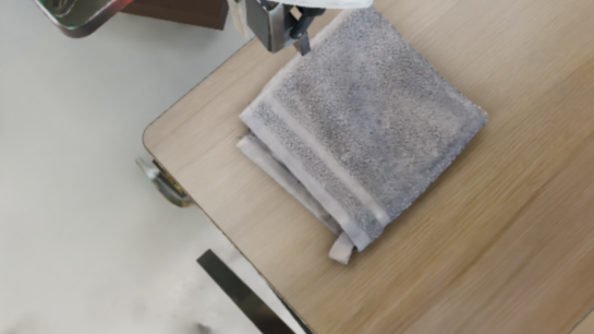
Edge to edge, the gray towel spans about 17.6 centimeters.
